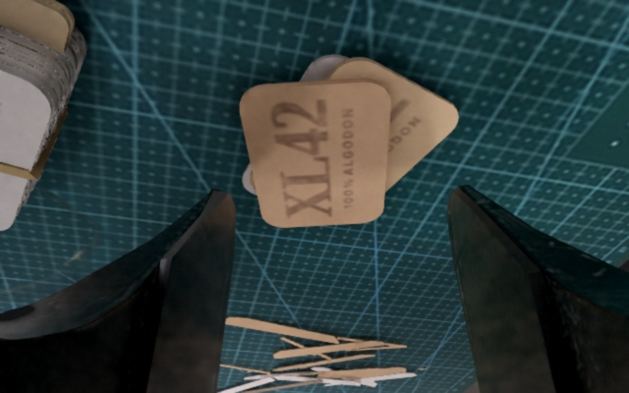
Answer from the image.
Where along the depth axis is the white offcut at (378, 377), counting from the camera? 29.7 centimeters
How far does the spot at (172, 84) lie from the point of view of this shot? 14.3 centimeters
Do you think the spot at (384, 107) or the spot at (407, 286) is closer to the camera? the spot at (384, 107)
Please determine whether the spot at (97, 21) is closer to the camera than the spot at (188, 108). yep
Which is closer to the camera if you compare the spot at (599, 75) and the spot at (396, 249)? the spot at (599, 75)
